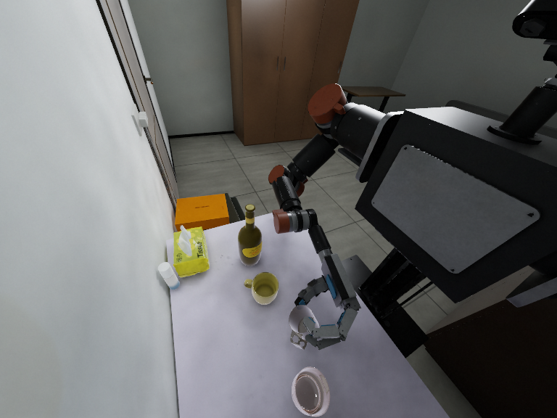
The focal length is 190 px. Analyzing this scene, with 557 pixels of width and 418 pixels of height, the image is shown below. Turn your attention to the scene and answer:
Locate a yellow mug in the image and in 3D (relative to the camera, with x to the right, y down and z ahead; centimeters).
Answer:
(266, 294), at (-4.0, 28.8, 64.7)

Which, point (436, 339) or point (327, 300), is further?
point (436, 339)

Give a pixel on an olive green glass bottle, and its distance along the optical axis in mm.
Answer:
[245, 247], 632 mm

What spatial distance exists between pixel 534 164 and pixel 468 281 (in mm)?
223

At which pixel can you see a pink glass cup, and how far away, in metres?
(316, 398), 0.473 metres

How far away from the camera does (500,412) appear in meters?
0.915

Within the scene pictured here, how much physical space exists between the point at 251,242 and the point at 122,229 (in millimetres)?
328

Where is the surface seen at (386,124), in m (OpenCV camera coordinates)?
(0.245, -0.192, 0.436)

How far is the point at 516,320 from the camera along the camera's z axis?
78.9cm

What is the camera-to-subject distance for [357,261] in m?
1.214

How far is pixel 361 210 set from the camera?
55.9cm

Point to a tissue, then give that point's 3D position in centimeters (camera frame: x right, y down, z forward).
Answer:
(183, 235), at (-30.4, 8.5, 61.5)

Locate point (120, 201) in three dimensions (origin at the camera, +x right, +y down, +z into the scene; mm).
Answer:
(-353, -17, 429)

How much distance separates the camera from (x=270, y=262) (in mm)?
744

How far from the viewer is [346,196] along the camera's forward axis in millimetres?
2313

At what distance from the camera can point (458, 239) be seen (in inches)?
14.10

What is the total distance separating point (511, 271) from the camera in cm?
30.8

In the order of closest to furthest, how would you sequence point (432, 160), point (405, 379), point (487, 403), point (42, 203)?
1. point (42, 203)
2. point (432, 160)
3. point (405, 379)
4. point (487, 403)

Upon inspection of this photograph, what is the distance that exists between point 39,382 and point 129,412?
0.581 feet

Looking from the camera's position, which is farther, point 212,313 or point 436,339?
point 436,339

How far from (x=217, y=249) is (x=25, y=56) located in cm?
63.4
